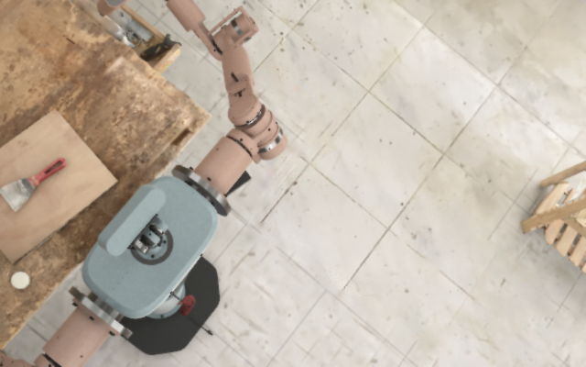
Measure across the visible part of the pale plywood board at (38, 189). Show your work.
True size ≈ 29.4 cm
Opposite edges: (2, 145), (66, 223)
Size in the image = sqrt((66 - 2)^2 + (223 - 145)^2) = 101 px
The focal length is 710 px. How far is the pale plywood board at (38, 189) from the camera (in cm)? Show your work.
Depth = focal length * true size / size in the image = 710 * 29.4 / 101 = 206.7 cm
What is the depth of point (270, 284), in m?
3.001
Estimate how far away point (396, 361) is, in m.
3.021
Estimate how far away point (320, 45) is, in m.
3.287
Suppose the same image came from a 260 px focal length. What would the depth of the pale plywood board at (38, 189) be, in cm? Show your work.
Depth = focal length * true size / size in the image = 260 * 29.4 / 101 = 75.7 cm
